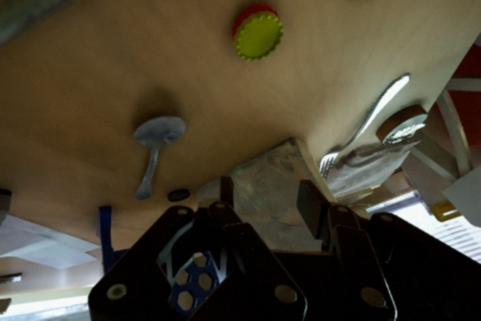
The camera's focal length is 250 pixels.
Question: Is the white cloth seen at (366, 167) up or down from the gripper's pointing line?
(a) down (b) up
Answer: a

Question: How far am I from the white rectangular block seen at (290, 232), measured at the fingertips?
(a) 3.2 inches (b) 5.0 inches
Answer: b

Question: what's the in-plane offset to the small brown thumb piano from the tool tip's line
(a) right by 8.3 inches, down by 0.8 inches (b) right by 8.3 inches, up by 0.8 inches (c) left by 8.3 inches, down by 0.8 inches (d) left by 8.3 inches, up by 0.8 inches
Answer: b

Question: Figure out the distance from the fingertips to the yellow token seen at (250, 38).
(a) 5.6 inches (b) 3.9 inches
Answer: b

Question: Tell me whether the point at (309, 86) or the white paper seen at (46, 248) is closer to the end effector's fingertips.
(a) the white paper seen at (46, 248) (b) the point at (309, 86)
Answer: b

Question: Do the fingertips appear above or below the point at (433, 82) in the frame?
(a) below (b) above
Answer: a

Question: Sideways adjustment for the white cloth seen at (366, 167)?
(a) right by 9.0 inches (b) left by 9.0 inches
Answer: a

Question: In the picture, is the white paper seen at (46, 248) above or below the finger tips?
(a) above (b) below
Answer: b

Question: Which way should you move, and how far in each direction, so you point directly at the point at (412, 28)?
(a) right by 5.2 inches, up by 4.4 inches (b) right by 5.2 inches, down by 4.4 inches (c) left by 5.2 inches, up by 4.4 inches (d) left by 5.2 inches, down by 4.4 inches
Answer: a

